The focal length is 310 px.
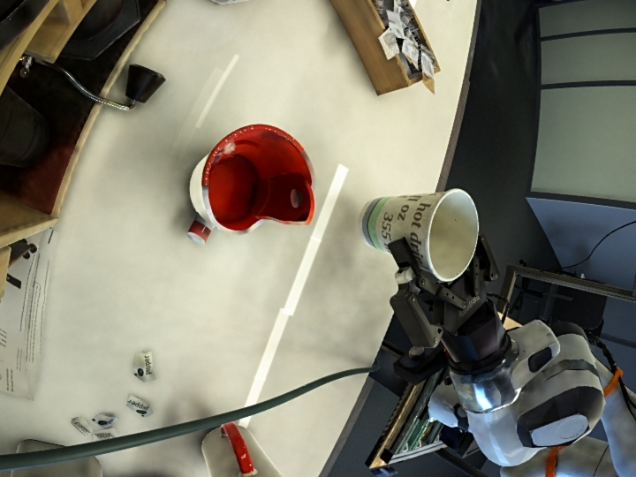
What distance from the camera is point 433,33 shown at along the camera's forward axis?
1.453ft

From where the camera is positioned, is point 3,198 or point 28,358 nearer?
point 3,198

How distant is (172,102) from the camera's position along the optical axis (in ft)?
0.847

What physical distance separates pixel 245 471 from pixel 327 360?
7.81 inches

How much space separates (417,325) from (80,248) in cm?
32.4

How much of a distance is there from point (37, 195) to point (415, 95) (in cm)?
51.1

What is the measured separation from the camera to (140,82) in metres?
0.213

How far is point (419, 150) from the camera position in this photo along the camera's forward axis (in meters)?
0.451

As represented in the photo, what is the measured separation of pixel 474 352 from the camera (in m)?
0.264

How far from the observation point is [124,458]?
0.857ft

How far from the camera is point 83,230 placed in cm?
23.0

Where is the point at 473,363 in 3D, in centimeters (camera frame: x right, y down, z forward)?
(15.9, 12.8, 26.6)

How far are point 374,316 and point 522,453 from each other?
29.7 cm

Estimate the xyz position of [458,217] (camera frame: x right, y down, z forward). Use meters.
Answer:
(0.151, -0.023, 0.303)

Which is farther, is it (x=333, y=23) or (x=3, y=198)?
(x=333, y=23)

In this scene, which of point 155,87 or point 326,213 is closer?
point 155,87

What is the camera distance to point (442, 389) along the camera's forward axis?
733mm
